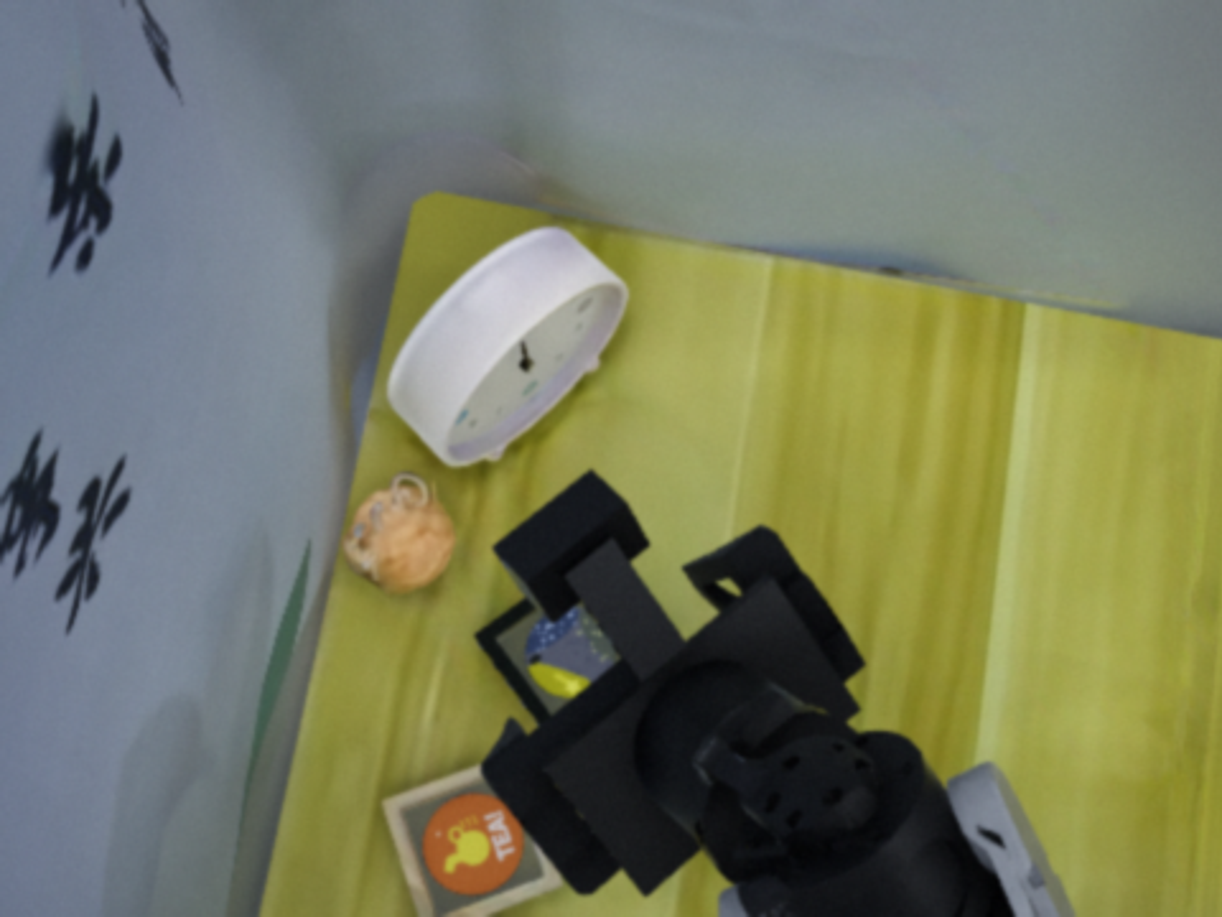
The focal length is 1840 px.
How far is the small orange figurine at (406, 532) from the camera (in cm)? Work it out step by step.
Actual size ≈ 5.1 cm
Edges: (361, 577), (437, 502)
Apparent size = sqrt((437 - 361)^2 + (577 - 502)^2) = 107 px
Distance from the camera = focal length * actual size / apparent size = 1840 * 5.1 / 107 = 87.7 cm
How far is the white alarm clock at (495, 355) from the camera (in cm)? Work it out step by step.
Actual size ≈ 11.5 cm
Edges: (417, 434), (594, 257)
Apparent size = sqrt((594 - 417)^2 + (434 - 257)^2) = 250 px
Distance from the camera = focal length * actual size / apparent size = 1840 * 11.5 / 250 = 84.6 cm
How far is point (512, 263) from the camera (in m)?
0.834
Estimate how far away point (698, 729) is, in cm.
60.0
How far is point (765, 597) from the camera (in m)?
0.646
